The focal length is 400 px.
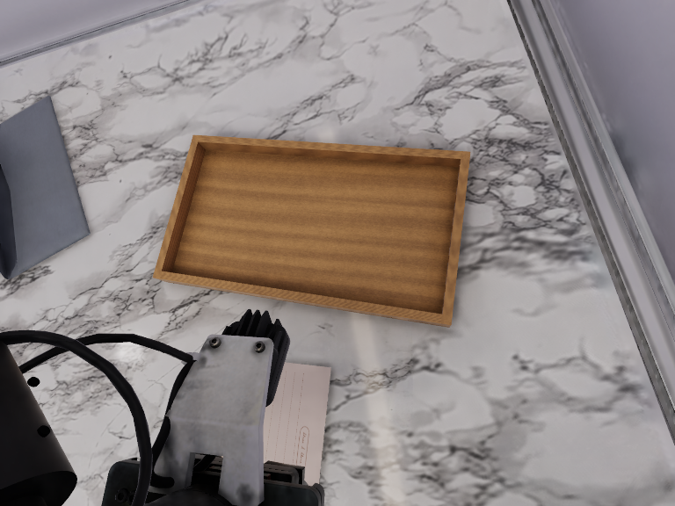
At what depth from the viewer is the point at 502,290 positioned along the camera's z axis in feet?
1.17

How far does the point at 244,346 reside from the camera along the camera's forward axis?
205mm

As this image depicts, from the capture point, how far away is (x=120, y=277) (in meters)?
0.44

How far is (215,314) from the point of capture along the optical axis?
1.323ft

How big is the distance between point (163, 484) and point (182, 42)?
51.2cm

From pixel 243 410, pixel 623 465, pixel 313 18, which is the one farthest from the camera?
pixel 313 18

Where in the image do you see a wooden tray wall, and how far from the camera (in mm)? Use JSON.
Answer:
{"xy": [287, 297], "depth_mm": 367}

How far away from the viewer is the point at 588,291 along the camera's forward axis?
0.34 metres

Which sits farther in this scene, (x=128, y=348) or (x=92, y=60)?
(x=92, y=60)

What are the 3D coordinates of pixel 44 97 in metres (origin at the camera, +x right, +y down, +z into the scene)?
(-0.389, -0.207, 0.531)

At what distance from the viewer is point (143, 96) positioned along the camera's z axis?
1.631 ft

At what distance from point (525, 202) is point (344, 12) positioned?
11.97 inches

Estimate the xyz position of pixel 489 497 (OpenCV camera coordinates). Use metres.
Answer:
(0.120, 0.194, 0.317)

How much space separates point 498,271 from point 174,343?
0.32 m

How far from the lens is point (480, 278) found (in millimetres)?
362

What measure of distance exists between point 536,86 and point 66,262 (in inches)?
21.29

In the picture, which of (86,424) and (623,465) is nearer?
(623,465)

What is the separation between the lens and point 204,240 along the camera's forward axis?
1.374 feet
